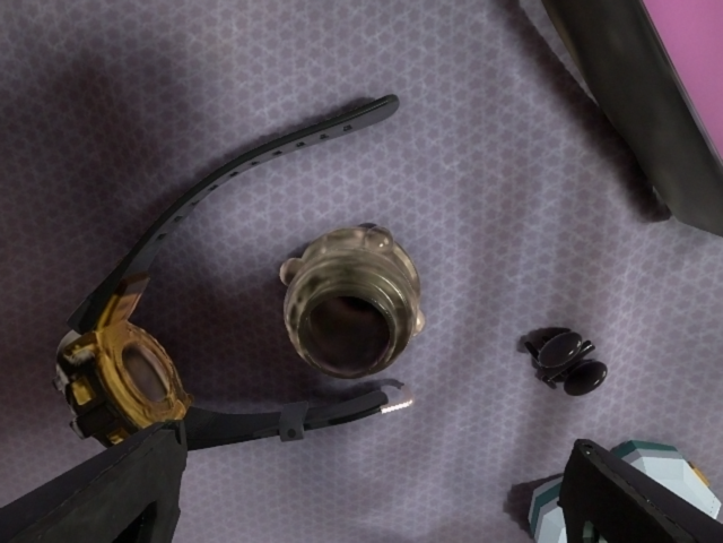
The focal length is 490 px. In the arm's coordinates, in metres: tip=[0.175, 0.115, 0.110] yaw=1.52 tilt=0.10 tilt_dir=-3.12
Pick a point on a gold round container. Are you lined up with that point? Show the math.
Gold round container: at (379, 295)
Spot straight below the gripper: (377, 309)
Error right in the image ≈ -0.001 m
Error up in the image ≈ 0.012 m
Image right, in the arm's axes = (cos(yaw), sin(yaw)) = (cos(1.52), sin(1.52)) = (0.051, 0.999)
Image up, in the arm's axes = (-sin(yaw), cos(yaw)) = (-0.999, 0.051)
Move = error right · image right + error up · image up = -0.001 · (0.051, 0.999) + 0.012 · (-0.999, 0.051) = (-0.012, 0.000) m
New position = tip + move = (0.175, 0.115) + (-0.012, 0.000) = (0.163, 0.115) m
Distance to move = √((-0.012)² + 0.000²) = 0.012 m
Lined up (within 0.02 m)? 0.012 < 0.02, so yes
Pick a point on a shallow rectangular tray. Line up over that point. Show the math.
Shallow rectangular tray: at (616, 68)
Spot straight below the gripper: (377, 309)
Error right in the image ≈ 0.058 m
Error up in the image ≈ 0.073 m
Image right, in the arm's axes = (cos(yaw), sin(yaw)) = (cos(1.52), sin(1.52)) = (0.051, 0.999)
Image up, in the arm's axes = (-sin(yaw), cos(yaw)) = (-0.999, 0.051)
Move = error right · image right + error up · image up = 0.058 · (0.051, 0.999) + 0.073 · (-0.999, 0.051) = (-0.070, 0.062) m
New position = tip + move = (0.175, 0.115) + (-0.070, 0.062) = (0.105, 0.177) m
Distance to move = √((-0.070)² + 0.062²) = 0.094 m
Lined up before the move (within 0.02 m)? 0.094 ≥ 0.02, so no
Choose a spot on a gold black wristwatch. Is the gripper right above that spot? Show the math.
Gold black wristwatch: at (124, 379)
Spot straight below the gripper: (377, 309)
Error right in the image ≈ -0.076 m
Error up in the image ≈ -0.018 m
Image right, in the arm's axes = (cos(yaw), sin(yaw)) = (cos(1.52), sin(1.52)) = (0.051, 0.999)
Image up, in the arm's axes = (-sin(yaw), cos(yaw)) = (-0.999, 0.051)
Move = error right · image right + error up · image up = -0.076 · (0.051, 0.999) + (-0.018) · (-0.999, 0.051) = (0.014, -0.077) m
New position = tip + move = (0.175, 0.115) + (0.014, -0.077) = (0.189, 0.038) m
Distance to move = √(0.014² + (-0.077)²) = 0.078 m
Lined up (within 0.02 m)? 0.078 ≥ 0.02, so no
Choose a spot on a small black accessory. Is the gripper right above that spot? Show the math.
Small black accessory: at (585, 382)
Spot straight below the gripper: (377, 309)
Error right in the image ≈ 0.067 m
Error up in the image ≈ -0.020 m
Image right, in the arm's axes = (cos(yaw), sin(yaw)) = (cos(1.52), sin(1.52)) = (0.051, 0.999)
Image up, in the arm's axes = (-sin(yaw), cos(yaw)) = (-0.999, 0.051)
Move = error right · image right + error up · image up = 0.067 · (0.051, 0.999) + (-0.020) · (-0.999, 0.051) = (0.023, 0.066) m
New position = tip + move = (0.175, 0.115) + (0.023, 0.066) = (0.198, 0.181) m
Distance to move = √(0.023² + 0.066²) = 0.070 m
Lined up (within 0.02 m)? 0.070 ≥ 0.02, so no
